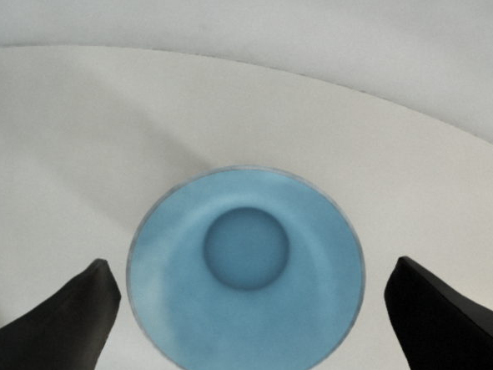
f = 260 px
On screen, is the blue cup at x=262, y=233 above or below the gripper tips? In the frame, the blue cup at x=262, y=233 is above the gripper tips.
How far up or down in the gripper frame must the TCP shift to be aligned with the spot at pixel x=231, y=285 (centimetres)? The up/down offset of the spot at pixel x=231, y=285 from the tool axis, in the end effector's frame, is 5 centimetres down.
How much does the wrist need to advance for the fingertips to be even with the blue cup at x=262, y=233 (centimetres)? 7 centimetres.
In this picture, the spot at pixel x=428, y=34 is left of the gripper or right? The spot at pixel x=428, y=34? right.
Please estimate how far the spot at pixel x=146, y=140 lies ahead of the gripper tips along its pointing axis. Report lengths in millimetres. Something like 98 millimetres.
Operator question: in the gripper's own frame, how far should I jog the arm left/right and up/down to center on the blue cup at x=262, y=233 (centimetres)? Go 1 centimetre to the right and 2 centimetres down.
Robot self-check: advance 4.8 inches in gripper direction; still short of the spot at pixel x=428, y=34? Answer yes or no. No
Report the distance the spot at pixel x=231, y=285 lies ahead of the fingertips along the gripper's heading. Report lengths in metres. 0.05 metres or so.
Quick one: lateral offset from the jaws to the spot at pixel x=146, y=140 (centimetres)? 7 centimetres to the left, approximately.
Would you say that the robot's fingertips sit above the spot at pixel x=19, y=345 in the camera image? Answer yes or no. Yes.
